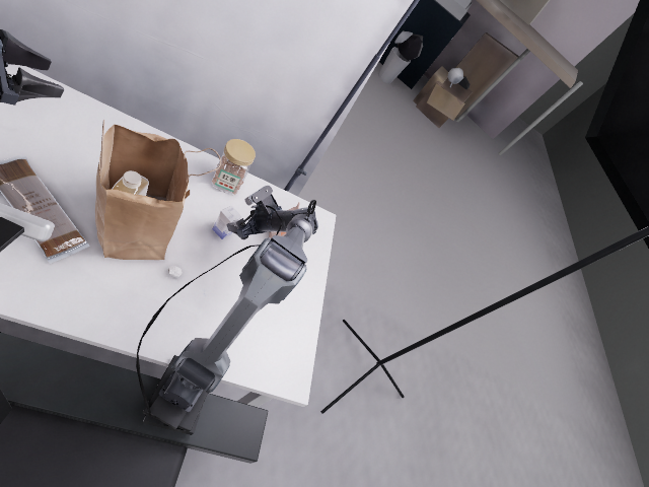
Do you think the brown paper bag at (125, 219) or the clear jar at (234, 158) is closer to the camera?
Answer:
The brown paper bag
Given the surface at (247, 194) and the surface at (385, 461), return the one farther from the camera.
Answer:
The surface at (385, 461)
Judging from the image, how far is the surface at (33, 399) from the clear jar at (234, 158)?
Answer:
0.74 metres
